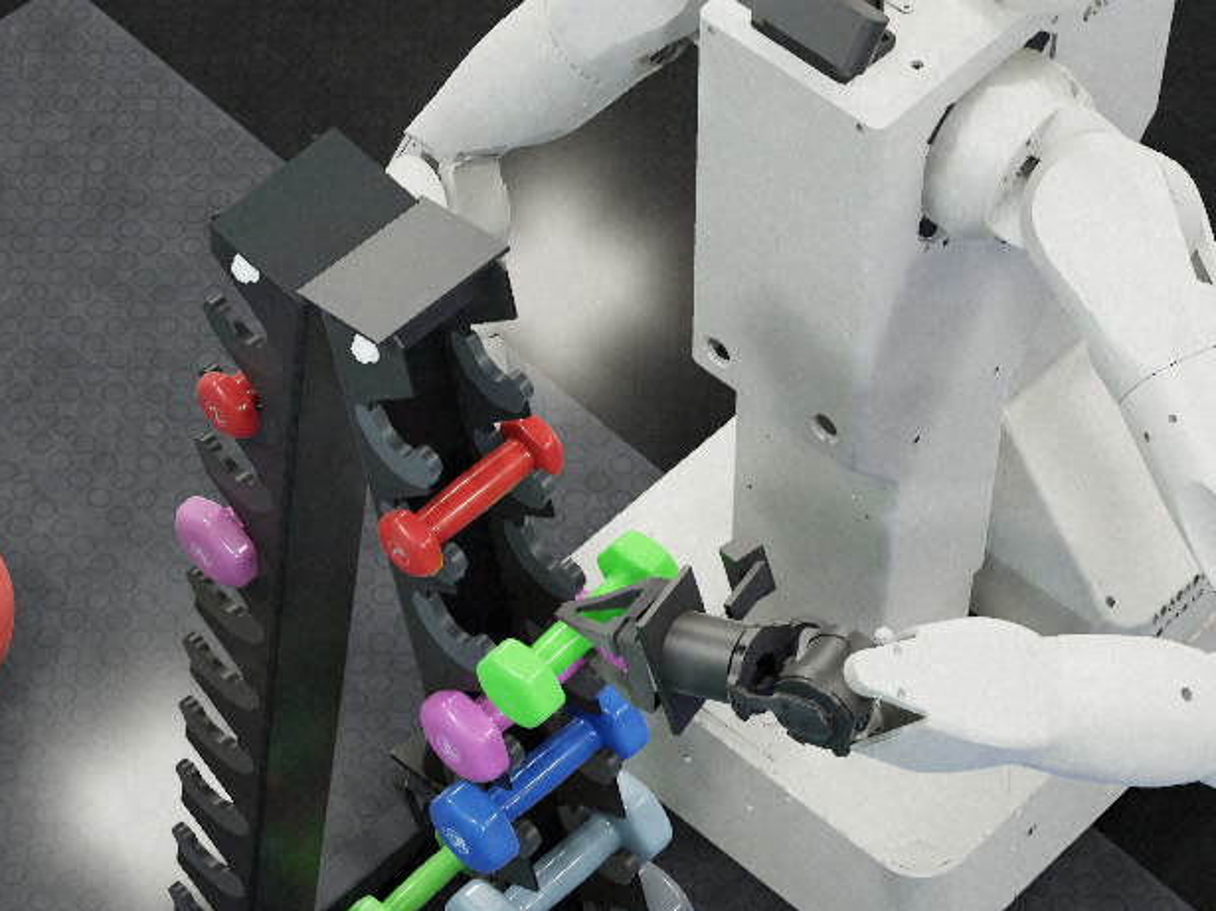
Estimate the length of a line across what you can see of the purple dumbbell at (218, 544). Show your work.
True span ≈ 7.9 cm
Edges: (187, 500), (246, 584)
Apparent span = √((246 - 187)² + (584 - 500)²) = 103 px
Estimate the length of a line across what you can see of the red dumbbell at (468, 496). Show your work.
True span ≈ 14.7 cm
Edges: (390, 558), (553, 431)
Apparent span = √((553 - 390)² + (558 - 431)²) = 207 px
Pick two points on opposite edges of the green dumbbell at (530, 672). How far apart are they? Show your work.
True span ≈ 7.6 cm
Edges: (496, 707), (573, 630)
Apparent span = √((573 - 496)² + (707 - 630)²) = 109 px
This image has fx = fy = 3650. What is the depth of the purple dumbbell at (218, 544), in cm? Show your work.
Depth = focal length · true span / apparent span = 3650 · 7.9 / 103 = 280.0 cm
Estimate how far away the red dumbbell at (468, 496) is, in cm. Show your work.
Depth = focal length · true span / apparent span = 3650 · 14.7 / 207 = 259.2 cm
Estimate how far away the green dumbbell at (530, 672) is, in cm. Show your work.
Depth = focal length · true span / apparent span = 3650 · 7.6 / 109 = 254.5 cm
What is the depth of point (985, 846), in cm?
335.4
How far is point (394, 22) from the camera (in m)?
4.332
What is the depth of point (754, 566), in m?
2.547
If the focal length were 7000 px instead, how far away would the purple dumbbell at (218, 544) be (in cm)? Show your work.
Depth = focal length · true span / apparent span = 7000 · 7.9 / 103 = 536.9 cm
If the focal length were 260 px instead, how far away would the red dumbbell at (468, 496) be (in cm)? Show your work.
Depth = focal length · true span / apparent span = 260 · 14.7 / 207 = 18.5 cm
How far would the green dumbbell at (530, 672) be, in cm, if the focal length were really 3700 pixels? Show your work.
Depth = focal length · true span / apparent span = 3700 · 7.6 / 109 = 258.0 cm
